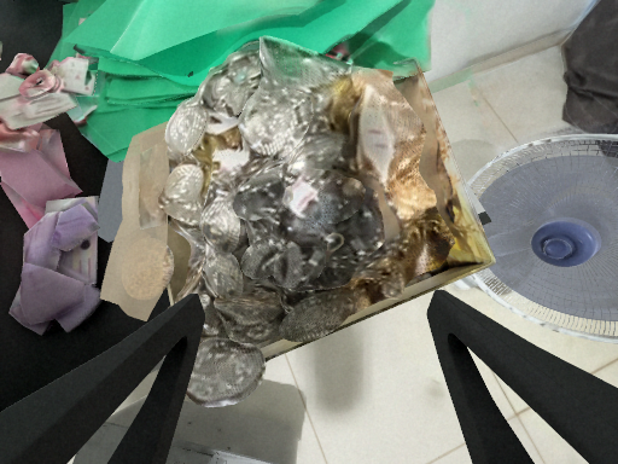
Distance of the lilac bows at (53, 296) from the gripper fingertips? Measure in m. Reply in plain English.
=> From the fingertips, the distance to the lilac bows comes to 0.227 m.
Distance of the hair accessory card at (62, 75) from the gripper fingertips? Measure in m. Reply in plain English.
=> From the fingertips, the distance to the hair accessory card at (62, 75) comes to 0.354 m.
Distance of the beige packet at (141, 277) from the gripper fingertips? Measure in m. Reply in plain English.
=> From the fingertips, the distance to the beige packet at (141, 277) comes to 0.125 m.
